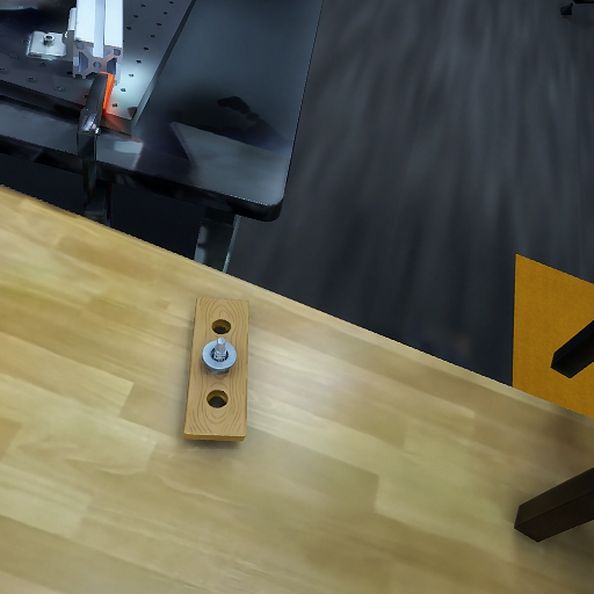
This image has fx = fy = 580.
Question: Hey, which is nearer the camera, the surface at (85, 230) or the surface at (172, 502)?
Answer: The surface at (172, 502)

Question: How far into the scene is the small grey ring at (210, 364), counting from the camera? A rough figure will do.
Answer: About 39 centimetres

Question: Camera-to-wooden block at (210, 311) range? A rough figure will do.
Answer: About 44 centimetres

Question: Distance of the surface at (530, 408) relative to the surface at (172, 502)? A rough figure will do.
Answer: About 30 centimetres

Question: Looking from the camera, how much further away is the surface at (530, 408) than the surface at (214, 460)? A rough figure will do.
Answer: About 9 centimetres

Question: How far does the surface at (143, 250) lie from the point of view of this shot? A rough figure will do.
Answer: About 48 centimetres

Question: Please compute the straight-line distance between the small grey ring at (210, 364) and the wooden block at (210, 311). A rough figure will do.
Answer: About 6 centimetres

